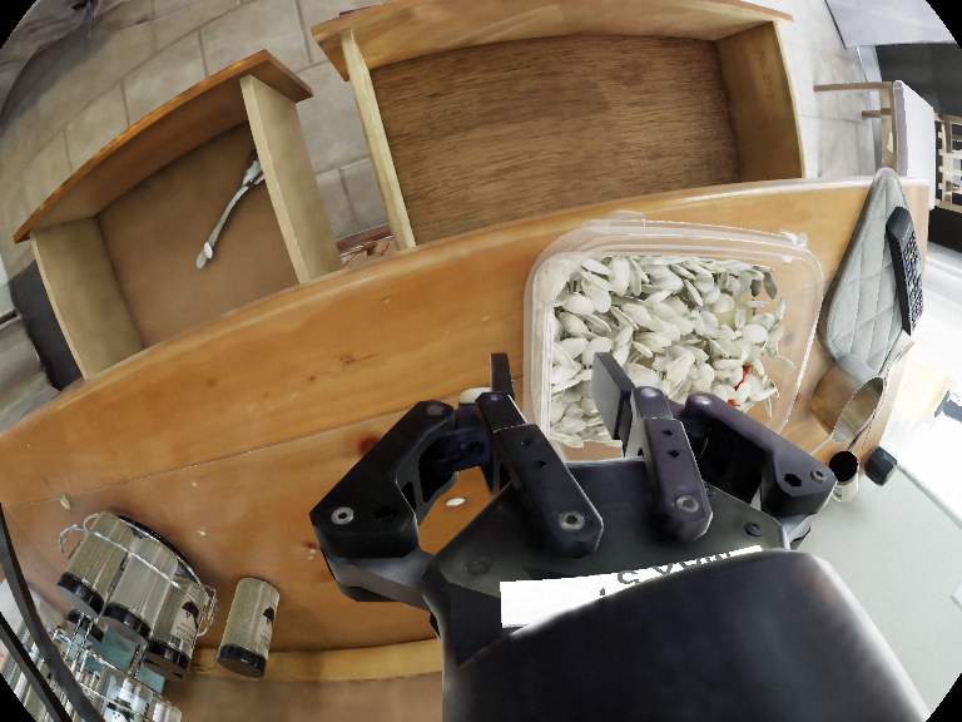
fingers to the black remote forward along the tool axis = 9 centimetres.
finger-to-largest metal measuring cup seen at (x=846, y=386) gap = 32 centimetres.
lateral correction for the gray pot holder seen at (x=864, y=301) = Right.
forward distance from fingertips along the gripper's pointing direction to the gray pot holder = 10 centimetres.
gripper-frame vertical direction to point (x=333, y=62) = Up.
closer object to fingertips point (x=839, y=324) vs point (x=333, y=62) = Point (x=839, y=324).
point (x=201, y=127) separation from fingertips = 42 centimetres.
